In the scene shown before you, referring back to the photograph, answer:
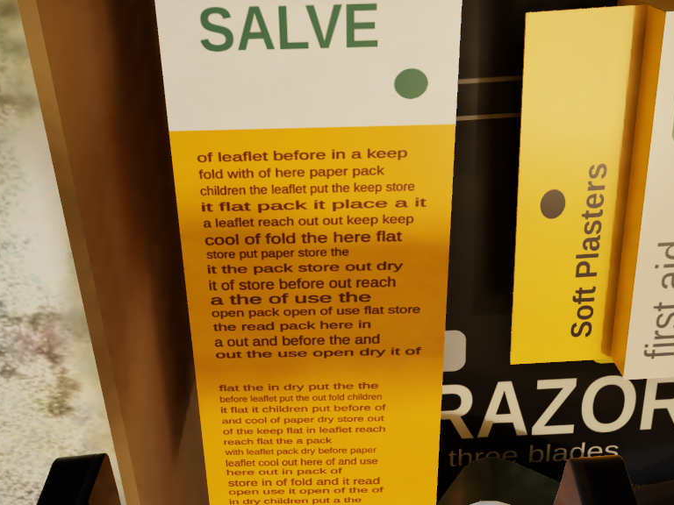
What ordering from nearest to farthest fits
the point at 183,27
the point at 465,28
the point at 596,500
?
the point at 596,500
the point at 183,27
the point at 465,28

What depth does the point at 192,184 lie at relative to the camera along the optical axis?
0.134 metres

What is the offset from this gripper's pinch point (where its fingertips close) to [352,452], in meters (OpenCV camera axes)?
(0.003, 0.009, 0.047)

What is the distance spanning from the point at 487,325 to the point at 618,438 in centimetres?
5.1

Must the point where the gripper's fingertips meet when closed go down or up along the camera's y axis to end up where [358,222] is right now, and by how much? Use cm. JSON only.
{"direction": "up", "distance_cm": 3.5}

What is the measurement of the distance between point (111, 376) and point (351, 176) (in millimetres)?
65

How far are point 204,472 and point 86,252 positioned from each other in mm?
128

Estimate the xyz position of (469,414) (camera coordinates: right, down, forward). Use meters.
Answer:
(0.034, 0.041, 0.208)

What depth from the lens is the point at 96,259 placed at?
152mm

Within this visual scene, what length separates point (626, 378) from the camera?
173 mm

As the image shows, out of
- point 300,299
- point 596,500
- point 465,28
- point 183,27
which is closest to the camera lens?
point 596,500

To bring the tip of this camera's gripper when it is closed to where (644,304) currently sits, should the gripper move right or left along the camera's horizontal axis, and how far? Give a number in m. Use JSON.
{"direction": "right", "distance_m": 0.062}

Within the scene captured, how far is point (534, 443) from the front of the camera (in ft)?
0.696

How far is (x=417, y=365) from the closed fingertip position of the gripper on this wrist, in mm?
42

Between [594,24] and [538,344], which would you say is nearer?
[594,24]

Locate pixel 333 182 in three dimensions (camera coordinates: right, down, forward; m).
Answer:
(-0.001, -0.012, 0.134)

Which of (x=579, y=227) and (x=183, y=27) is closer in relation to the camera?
(x=183, y=27)

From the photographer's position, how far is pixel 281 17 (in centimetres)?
12.2

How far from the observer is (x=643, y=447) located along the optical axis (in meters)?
0.214

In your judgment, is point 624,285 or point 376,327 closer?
point 376,327

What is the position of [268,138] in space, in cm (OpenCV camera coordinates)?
(-1.1, -1.8, 13.1)

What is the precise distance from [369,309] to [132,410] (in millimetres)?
61

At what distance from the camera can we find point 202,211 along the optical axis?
0.136m

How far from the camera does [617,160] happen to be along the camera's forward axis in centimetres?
16.1

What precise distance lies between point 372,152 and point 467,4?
1.98 inches

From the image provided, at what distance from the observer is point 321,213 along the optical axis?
0.137 metres
